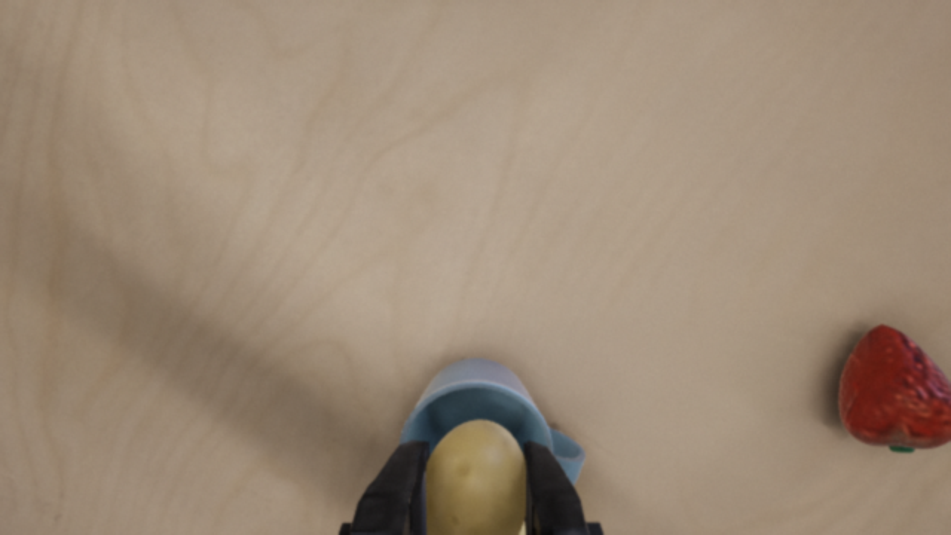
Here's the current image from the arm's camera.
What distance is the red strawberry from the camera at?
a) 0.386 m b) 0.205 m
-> b
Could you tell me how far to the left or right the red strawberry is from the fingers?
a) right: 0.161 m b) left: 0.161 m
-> a
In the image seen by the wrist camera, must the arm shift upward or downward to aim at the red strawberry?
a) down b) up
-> b
